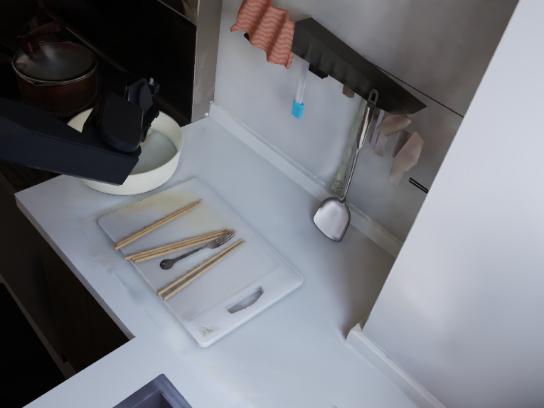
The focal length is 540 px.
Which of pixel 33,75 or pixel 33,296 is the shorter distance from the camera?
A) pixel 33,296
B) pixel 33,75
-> B
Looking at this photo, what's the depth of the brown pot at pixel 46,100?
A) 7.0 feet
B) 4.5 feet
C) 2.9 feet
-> B
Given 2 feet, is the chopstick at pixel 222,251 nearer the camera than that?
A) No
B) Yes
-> A
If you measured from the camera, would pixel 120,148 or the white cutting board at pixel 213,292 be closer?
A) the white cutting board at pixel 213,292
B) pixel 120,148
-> B
